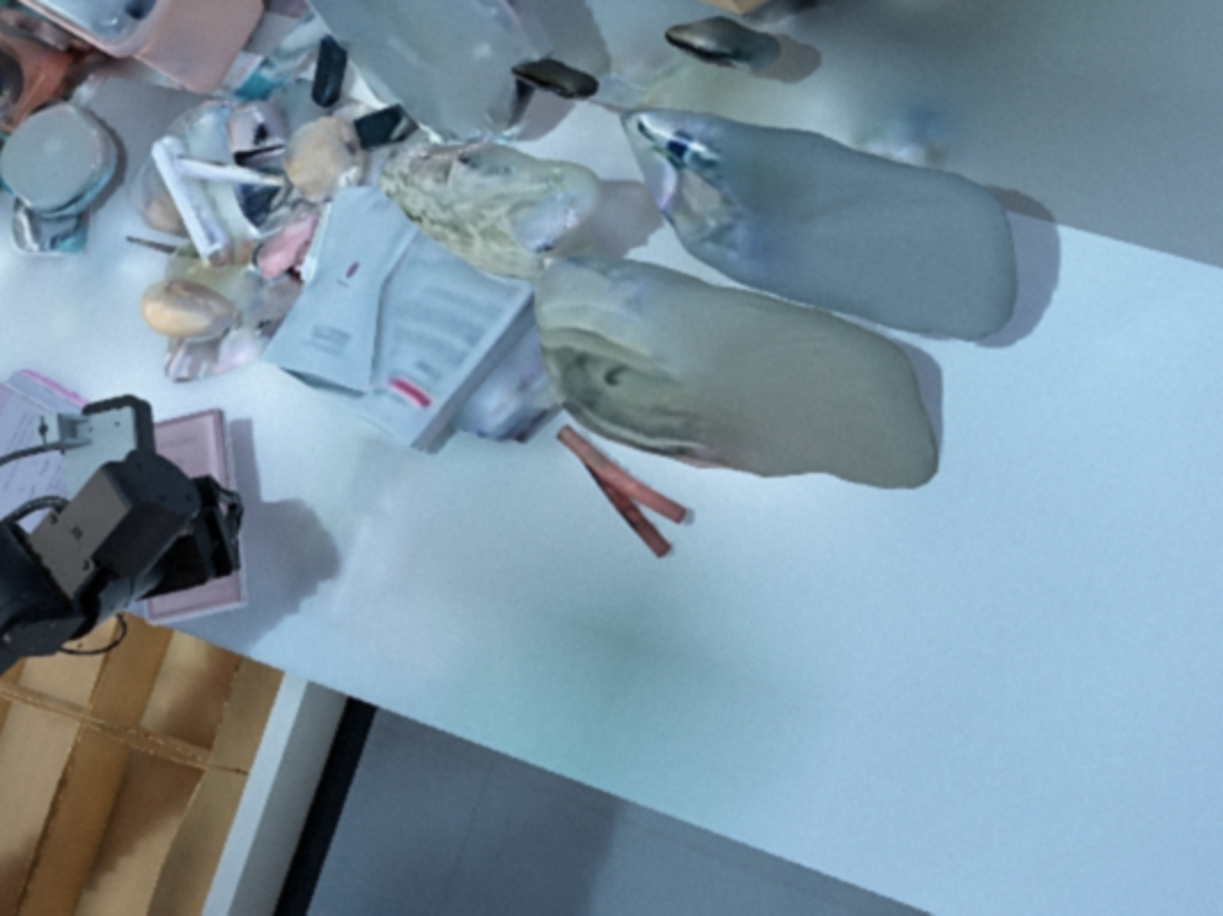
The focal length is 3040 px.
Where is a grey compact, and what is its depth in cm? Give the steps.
Location: (51, 168)
Edge pixels: (20, 197), (96, 121)
Size in pixels = √((96 - 20)² + (197 - 121)²) = 107 px
Real size ≈ 7.7 cm
Depth = focal length · real size / size in pixels = 3040 · 7.7 / 107 = 218.8 cm
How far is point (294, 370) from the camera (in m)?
2.094
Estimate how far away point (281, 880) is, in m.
2.192
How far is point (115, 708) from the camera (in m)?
2.270
